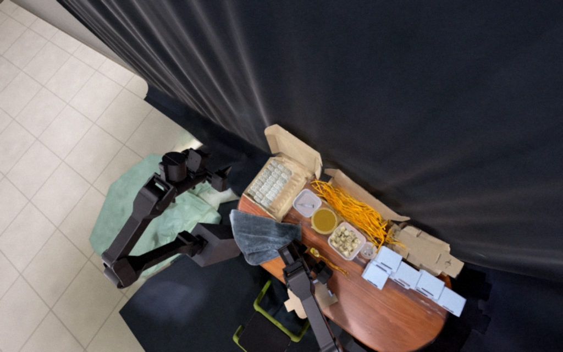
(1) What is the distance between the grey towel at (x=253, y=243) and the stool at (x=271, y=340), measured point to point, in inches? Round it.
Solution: around 20 inches
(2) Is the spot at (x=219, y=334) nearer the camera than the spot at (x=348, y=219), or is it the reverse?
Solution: the spot at (x=348, y=219)
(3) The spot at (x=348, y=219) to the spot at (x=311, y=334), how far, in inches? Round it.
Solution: around 33 inches
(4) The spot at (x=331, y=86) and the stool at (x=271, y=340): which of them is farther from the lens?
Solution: the stool at (x=271, y=340)
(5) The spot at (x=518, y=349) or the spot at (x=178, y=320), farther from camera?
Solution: the spot at (x=178, y=320)
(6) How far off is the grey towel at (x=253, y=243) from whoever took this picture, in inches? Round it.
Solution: around 36 inches
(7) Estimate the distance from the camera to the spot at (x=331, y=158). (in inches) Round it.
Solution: around 35 inches
